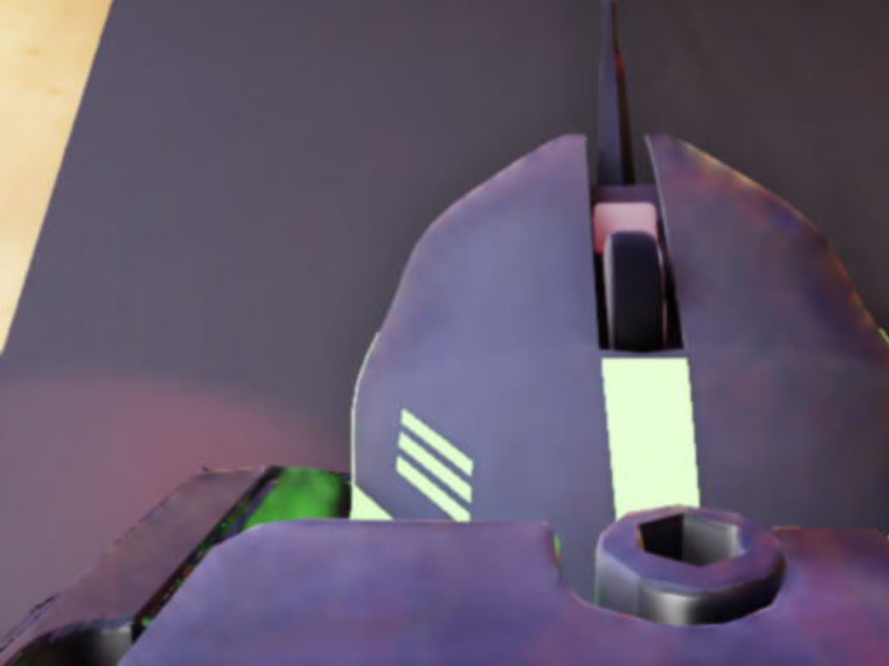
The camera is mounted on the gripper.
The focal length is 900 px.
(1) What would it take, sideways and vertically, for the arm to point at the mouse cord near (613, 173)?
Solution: left 0 cm / up 4 cm
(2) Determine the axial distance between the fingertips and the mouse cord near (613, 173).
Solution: 3 cm
